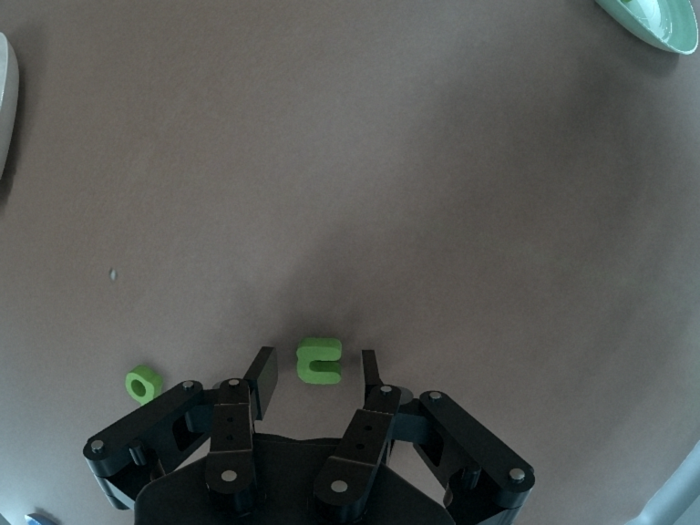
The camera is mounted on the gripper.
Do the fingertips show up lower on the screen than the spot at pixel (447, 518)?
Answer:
No.
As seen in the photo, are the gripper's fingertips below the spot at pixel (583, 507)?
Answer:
No.
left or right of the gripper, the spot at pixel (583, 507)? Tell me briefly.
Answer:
That's right.
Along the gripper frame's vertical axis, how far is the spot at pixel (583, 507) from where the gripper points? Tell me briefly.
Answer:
About 9.0 inches down.
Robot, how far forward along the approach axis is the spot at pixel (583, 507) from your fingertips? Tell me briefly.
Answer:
I'd say 0.2 inches.
